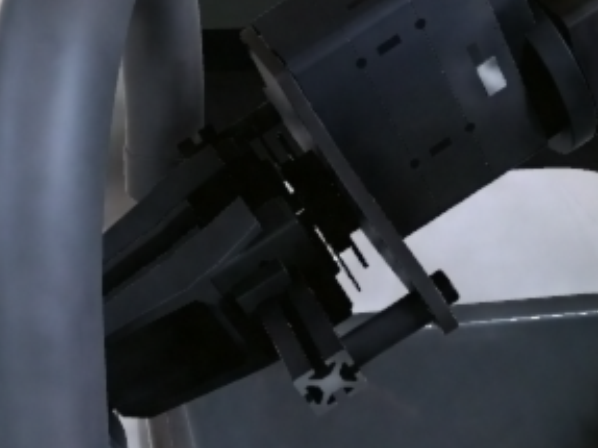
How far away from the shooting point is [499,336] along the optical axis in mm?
318

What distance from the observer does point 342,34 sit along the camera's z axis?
6.82 inches

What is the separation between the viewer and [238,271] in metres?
0.180

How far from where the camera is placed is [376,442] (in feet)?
1.036

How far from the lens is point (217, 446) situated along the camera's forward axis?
293 millimetres

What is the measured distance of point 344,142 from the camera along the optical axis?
0.597 feet

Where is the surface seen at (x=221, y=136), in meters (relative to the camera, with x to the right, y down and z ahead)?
(-0.018, -0.021, 0.238)

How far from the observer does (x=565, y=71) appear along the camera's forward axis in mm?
184

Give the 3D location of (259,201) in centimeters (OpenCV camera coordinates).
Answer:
(-0.8, -0.5, 21.1)

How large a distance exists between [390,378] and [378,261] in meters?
0.059

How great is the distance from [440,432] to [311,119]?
17.4 cm

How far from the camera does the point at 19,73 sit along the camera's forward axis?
0.147 metres

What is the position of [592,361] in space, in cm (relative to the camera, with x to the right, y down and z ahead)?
(9.6, 4.5, 32.8)

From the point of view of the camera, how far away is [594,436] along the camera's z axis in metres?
0.332
